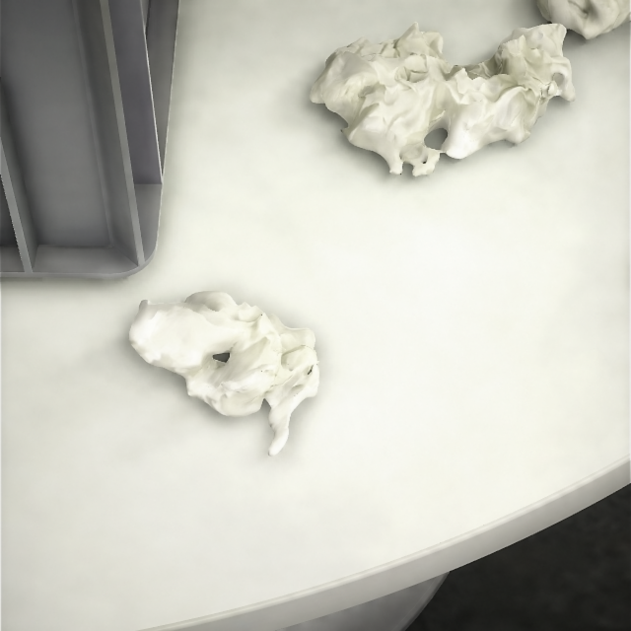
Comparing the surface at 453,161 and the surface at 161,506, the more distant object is the surface at 453,161.
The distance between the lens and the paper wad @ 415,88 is 68.6 cm.
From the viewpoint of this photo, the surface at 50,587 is 57.6 cm away.
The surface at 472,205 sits 68.8 cm from the camera.
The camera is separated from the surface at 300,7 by 76.7 cm.
